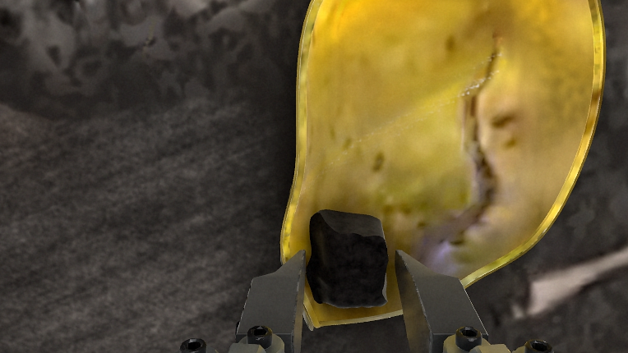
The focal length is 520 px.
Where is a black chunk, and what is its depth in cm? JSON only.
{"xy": [350, 252], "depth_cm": 16.5}
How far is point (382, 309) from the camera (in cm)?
18.7
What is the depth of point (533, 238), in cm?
16.0
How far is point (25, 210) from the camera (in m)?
0.19
